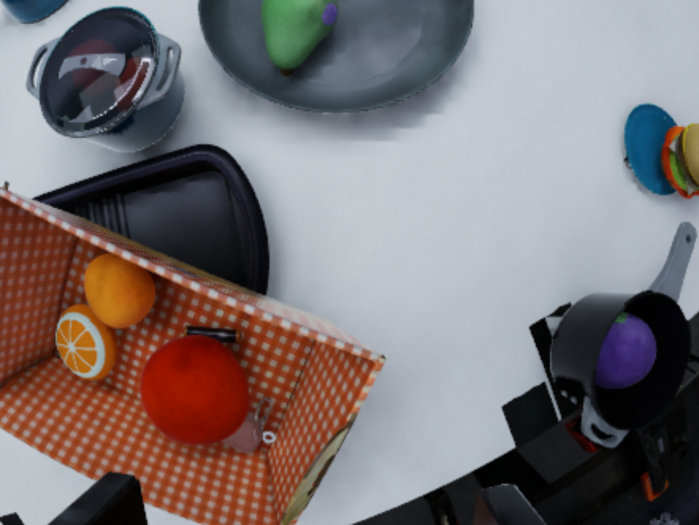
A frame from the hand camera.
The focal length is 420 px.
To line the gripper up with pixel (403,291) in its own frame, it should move 6.1 centimeters to the right and 2.4 centimeters up.
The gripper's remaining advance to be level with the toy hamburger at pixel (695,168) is 22.5 centimeters.
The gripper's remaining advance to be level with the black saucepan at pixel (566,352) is 23.6 centimeters.
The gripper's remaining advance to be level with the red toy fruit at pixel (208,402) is 17.3 centimeters.
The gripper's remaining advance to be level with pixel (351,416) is 16.8 centimeters.
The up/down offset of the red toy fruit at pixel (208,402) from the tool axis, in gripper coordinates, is 3.9 centimeters down.
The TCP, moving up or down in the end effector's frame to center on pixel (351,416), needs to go 4.3 centimeters down.
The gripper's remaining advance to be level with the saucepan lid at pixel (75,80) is 18.8 centimeters.
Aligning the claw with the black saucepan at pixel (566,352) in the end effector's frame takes 19.3 centimeters to the right and 2.9 centimeters down.
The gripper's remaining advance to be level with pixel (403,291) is 28.1 centimeters.
